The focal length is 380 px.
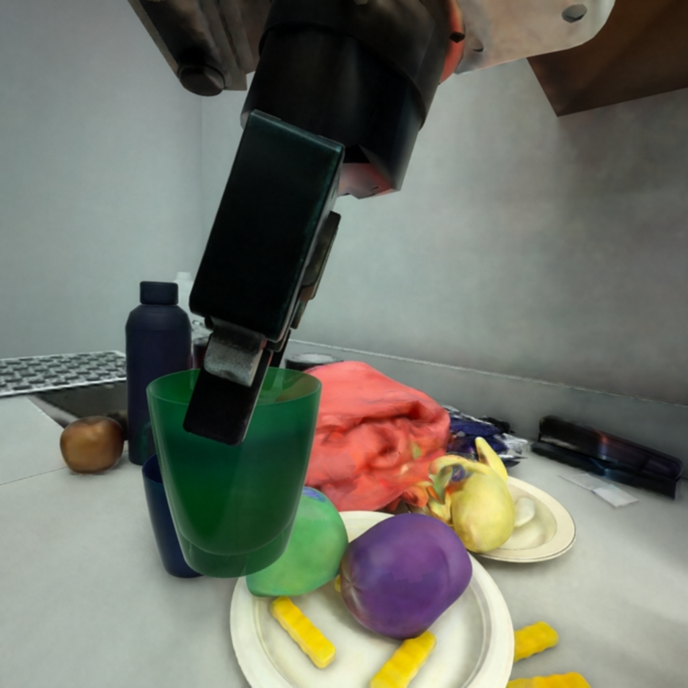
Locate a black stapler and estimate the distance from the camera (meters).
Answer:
(564, 447), 0.544 meters

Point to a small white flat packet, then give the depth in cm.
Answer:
(615, 495), 43.3 cm

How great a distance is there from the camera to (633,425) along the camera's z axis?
0.518 metres

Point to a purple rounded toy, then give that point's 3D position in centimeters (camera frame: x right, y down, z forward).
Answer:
[385,560], at (2.5, 13.1, 22.7)

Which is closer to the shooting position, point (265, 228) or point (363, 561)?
point (265, 228)

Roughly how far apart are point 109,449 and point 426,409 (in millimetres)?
368

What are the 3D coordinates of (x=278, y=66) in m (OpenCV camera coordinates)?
(-0.024, -0.100, 0.136)

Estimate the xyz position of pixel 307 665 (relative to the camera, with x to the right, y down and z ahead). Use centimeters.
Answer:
(-2.1, 18.6, 21.8)

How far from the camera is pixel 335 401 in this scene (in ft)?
1.503

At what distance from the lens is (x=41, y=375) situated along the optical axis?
0.817 metres

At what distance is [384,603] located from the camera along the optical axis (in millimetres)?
219

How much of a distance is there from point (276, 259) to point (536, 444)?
58.0cm

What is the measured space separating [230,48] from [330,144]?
0.128 metres

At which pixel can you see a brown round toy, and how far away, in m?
(95, 449), 0.416 m

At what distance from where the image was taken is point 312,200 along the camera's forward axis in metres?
0.103

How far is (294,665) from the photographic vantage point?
8.56 inches

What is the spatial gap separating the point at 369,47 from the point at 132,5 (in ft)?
0.344

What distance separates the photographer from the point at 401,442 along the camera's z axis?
426mm

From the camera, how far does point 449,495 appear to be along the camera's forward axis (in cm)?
33.5

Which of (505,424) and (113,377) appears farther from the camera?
(113,377)

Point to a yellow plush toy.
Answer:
[484,529]

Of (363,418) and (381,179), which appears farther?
(363,418)
